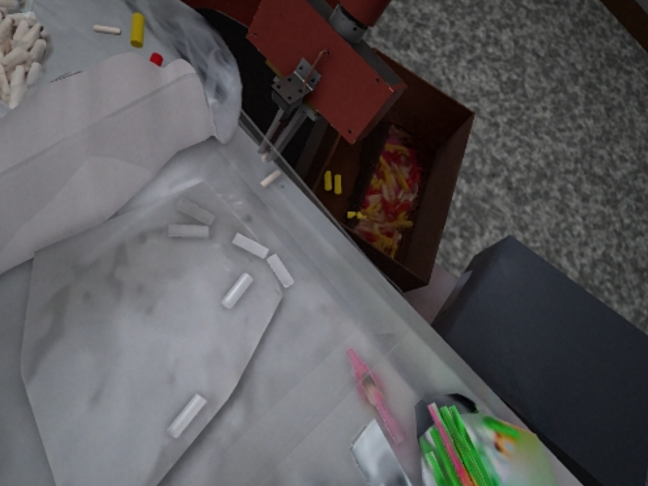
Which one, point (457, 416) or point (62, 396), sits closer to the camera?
point (62, 396)

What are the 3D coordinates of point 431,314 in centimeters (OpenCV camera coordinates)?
(27.3, 17.8, 97.3)

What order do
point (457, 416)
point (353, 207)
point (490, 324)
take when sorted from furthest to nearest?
point (353, 207), point (490, 324), point (457, 416)

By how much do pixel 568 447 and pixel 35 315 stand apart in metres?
0.875

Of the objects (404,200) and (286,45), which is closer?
(286,45)

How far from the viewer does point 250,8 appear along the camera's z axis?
1182mm

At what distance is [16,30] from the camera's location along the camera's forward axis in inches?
20.87

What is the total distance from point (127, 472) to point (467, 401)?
404 millimetres

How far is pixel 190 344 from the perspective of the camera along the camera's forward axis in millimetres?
455

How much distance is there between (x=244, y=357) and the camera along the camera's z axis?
18.59 inches

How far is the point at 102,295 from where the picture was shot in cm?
45.4

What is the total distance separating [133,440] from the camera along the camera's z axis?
16.40 inches

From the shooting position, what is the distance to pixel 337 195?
3.142 ft

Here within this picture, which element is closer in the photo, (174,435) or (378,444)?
(174,435)

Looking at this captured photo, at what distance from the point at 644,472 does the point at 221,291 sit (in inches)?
34.78

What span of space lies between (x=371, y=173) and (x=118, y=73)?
0.629 metres

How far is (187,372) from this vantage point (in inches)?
17.58

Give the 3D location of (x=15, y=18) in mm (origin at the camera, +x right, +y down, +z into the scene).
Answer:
(-391, -285, 536)

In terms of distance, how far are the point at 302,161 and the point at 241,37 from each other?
0.403m

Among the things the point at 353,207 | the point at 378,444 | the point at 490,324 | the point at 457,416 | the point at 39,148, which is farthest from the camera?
the point at 353,207

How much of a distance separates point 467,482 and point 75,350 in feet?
1.494

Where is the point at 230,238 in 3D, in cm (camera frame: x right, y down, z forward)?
(-11.6, -0.6, 51.0)

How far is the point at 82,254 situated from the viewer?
18.47 inches
